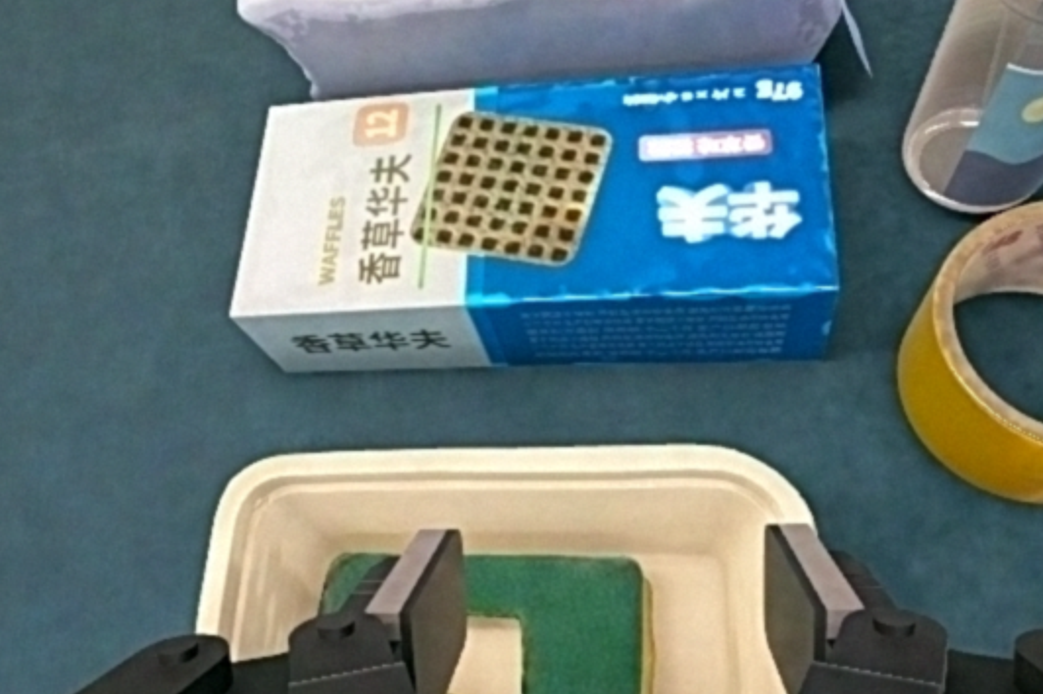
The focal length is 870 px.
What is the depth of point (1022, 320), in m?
0.327
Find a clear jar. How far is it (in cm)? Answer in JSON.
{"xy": [981, 140], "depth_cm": 30.2}
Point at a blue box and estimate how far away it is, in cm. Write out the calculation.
Position in the image: (538, 210)
Endpoints: (241, 254), (832, 210)
Size in the image = sqrt((832 - 241)^2 + (254 - 210)^2) = 593 px
Real size ≈ 21.1 cm
Distance from the camera = focal length * real size / size in the image = 870 * 21.1 / 593 = 31.0 cm
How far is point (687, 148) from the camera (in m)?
0.310
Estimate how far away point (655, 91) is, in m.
0.321
